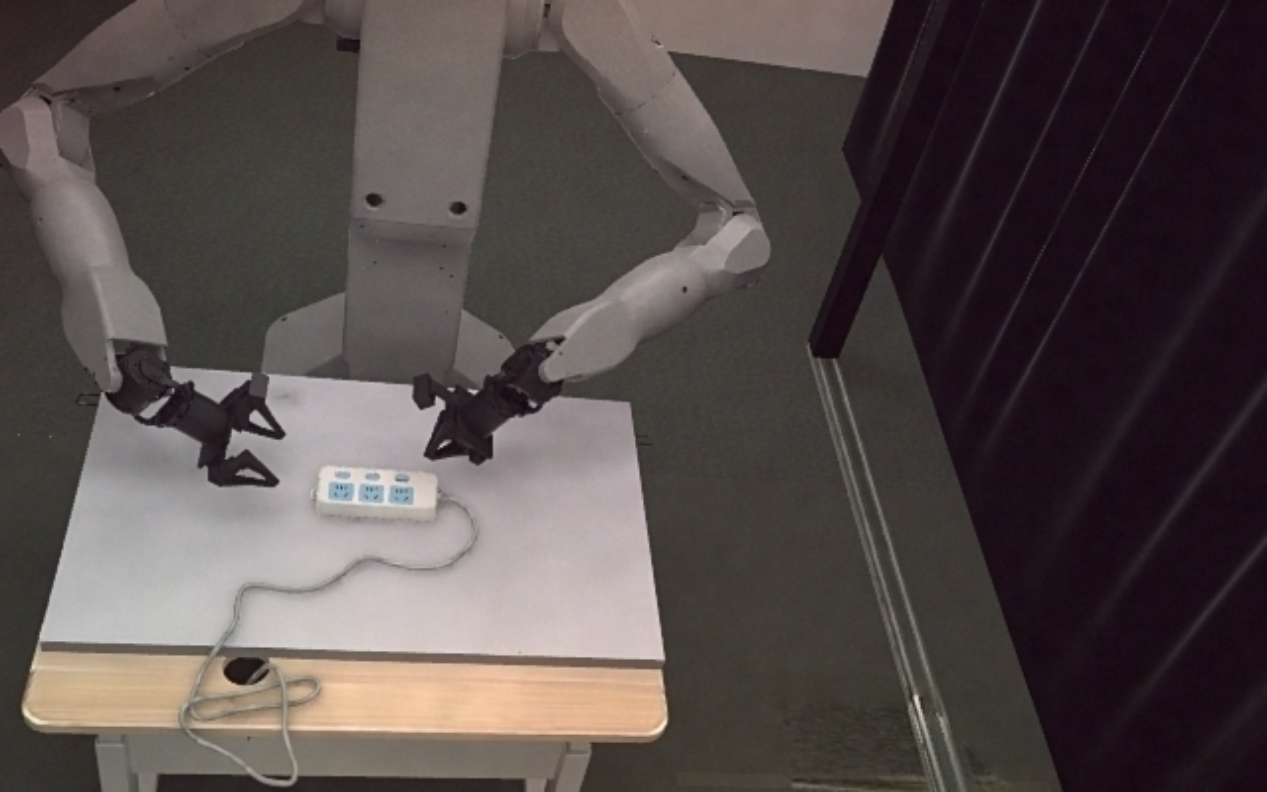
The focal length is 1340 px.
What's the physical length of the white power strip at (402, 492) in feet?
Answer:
0.6 ft
